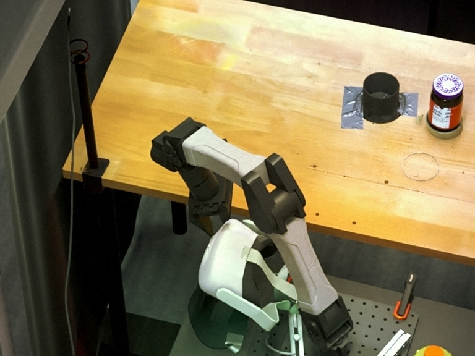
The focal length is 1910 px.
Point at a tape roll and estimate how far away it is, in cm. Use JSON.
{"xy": [448, 136], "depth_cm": 414.2}
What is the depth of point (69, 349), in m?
4.637
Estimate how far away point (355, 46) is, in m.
4.332
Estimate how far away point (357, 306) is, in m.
3.879
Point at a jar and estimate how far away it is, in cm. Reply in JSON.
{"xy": [438, 115], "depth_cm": 411.0}
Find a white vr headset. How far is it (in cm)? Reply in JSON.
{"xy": [238, 256], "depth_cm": 371.1}
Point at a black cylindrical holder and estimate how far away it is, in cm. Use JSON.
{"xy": [373, 92], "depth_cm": 423.4}
